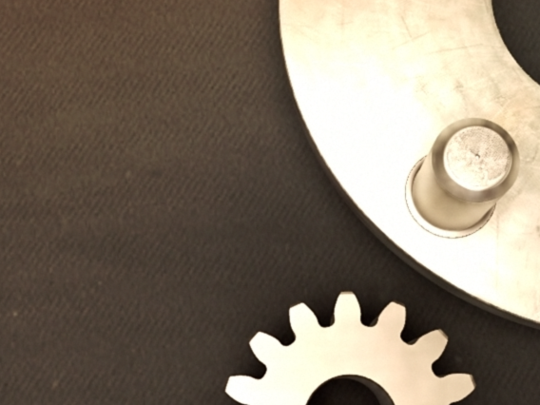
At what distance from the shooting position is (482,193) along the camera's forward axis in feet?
0.43

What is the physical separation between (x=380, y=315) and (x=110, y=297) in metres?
0.06

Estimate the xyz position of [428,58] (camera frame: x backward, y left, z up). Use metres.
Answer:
(-0.162, -0.032, 0.029)

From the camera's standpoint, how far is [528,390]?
154 millimetres

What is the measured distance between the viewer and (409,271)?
0.526 ft

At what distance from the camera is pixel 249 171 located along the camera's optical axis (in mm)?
166

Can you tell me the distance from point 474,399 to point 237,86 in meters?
0.08

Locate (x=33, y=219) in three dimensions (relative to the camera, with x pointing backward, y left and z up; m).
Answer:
(-0.166, 0.048, -0.003)

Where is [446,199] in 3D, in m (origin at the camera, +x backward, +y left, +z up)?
(-0.135, -0.029, 0.001)

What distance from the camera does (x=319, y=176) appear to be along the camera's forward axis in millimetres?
166

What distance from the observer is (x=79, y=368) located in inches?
6.26

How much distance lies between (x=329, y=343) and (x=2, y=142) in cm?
8.3

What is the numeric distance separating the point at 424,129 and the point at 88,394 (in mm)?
83

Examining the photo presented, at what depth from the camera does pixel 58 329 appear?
0.16 meters

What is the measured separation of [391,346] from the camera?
13.2 cm

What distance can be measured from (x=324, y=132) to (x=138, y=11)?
0.165 feet

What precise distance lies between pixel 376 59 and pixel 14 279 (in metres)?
0.09

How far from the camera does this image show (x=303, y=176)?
0.17 m
